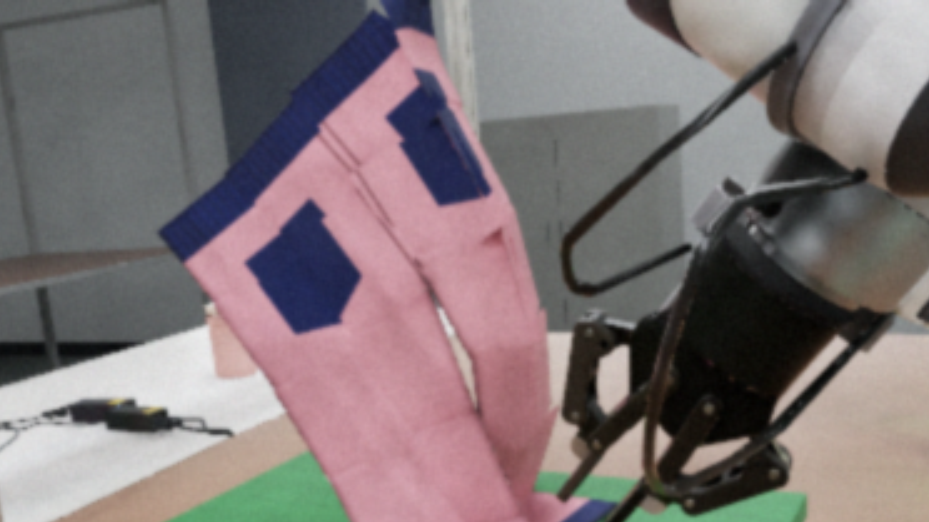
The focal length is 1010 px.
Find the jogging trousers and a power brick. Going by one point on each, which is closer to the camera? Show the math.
Jogging trousers: pixel (325, 173), depth ≈ 73.3 cm
Power brick: pixel (123, 415), depth ≈ 154.3 cm
Depths: 73.3 < 154.3
Answer: jogging trousers
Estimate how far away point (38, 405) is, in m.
1.78
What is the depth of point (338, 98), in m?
0.73
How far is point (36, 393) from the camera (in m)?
1.89
